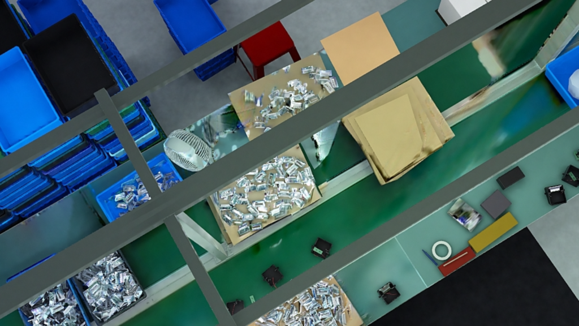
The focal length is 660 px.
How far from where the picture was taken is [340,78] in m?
3.546

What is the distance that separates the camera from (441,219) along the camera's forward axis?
10.935 ft

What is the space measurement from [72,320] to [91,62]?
124.0 cm

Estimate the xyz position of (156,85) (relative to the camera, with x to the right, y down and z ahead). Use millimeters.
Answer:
(-460, -270, 2301)

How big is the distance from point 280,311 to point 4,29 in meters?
1.944

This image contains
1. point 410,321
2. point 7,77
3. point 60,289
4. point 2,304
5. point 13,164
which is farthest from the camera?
point 410,321

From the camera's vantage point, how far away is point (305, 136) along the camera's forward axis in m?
2.189

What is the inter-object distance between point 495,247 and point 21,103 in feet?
9.082

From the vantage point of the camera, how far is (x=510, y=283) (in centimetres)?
395.4

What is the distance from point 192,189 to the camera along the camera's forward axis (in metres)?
2.161

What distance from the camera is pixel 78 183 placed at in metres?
3.566

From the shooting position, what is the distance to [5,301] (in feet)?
6.897

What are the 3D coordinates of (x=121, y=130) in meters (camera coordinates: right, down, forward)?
(-0.565, -0.109, 2.228)

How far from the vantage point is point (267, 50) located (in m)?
3.950

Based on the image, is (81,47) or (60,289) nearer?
(81,47)

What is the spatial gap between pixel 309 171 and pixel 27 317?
5.062 ft
